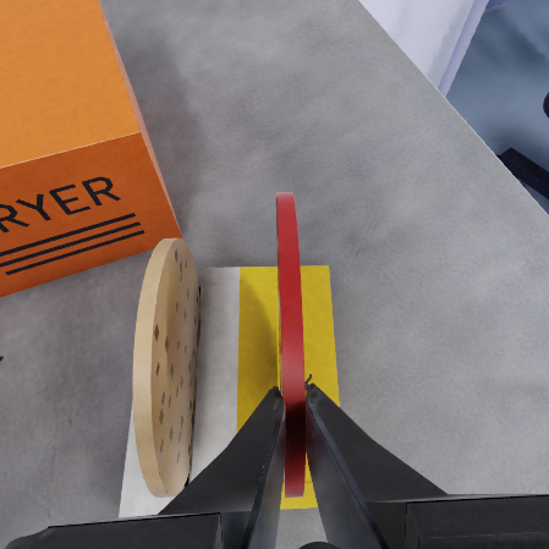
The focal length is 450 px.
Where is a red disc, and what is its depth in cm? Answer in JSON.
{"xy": [296, 385], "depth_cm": 12.0}
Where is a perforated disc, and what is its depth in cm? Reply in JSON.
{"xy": [176, 369], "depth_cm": 19.1}
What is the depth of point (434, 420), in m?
0.261
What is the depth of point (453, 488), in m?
0.245
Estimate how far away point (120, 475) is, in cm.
23.8
